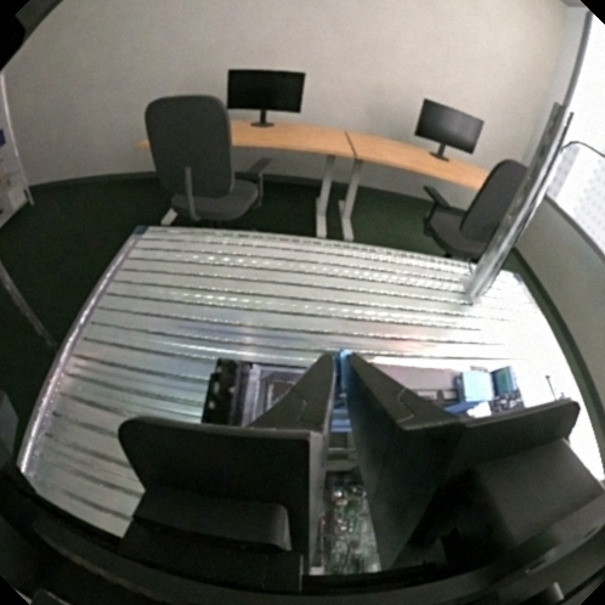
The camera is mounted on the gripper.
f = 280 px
Of the point at (x=549, y=397) and the point at (x=546, y=145), nearest the camera position is the point at (x=549, y=397).
In camera coordinates, the point at (x=202, y=522) has a depth of 3.0 cm.
Relative to the camera, the point at (x=502, y=177) sits at a depth of 103.6 cm.
The point at (x=433, y=457) lies at roughly 3.6 cm from the camera.
Measured from the camera, the point at (x=134, y=396) is 37.8 cm away.
The point at (x=91, y=345) appears at a camera distance of 42.2 cm.
